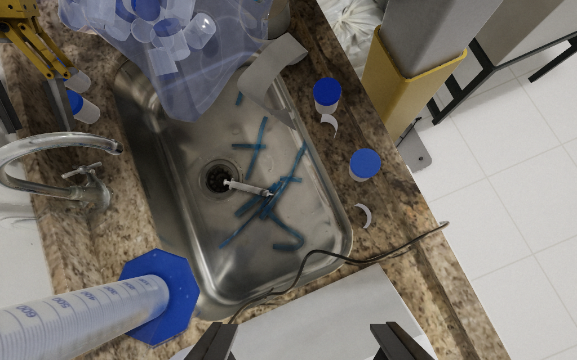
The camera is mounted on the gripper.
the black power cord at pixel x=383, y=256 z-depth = 45 cm
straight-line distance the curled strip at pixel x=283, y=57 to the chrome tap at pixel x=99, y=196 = 40 cm
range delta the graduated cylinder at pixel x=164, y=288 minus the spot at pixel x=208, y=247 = -20 cm
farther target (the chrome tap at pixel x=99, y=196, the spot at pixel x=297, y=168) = the spot at pixel x=297, y=168
